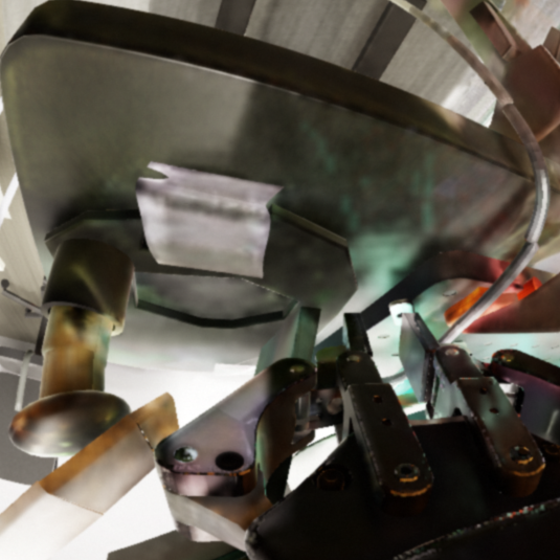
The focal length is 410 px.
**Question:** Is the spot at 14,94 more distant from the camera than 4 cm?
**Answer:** yes

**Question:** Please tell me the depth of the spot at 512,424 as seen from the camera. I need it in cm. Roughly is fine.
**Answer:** 8 cm

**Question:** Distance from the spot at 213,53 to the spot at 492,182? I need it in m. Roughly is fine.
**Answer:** 0.09 m

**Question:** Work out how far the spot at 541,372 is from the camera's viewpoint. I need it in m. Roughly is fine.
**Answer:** 0.11 m

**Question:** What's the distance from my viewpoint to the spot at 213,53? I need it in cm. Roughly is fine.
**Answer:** 8 cm

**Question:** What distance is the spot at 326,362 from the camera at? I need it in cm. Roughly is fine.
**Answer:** 14 cm

